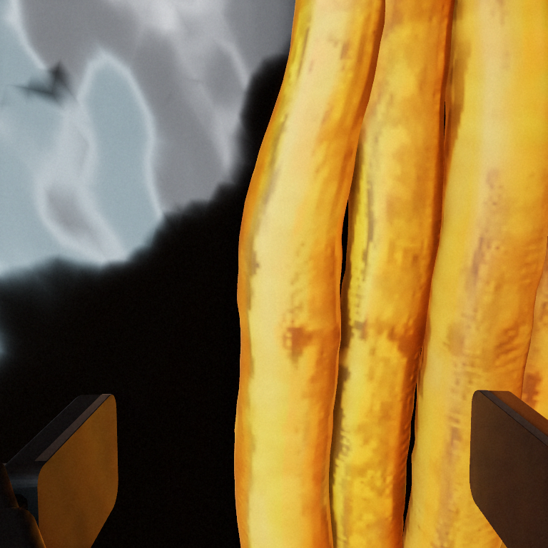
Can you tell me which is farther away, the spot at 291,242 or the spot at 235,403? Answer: spot at 235,403
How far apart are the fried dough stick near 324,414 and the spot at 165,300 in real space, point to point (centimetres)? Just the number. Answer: 6.8
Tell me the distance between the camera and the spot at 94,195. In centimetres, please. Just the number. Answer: 19.8
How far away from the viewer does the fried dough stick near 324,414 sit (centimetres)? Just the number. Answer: 20.4
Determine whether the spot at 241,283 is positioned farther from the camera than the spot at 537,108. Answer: Yep
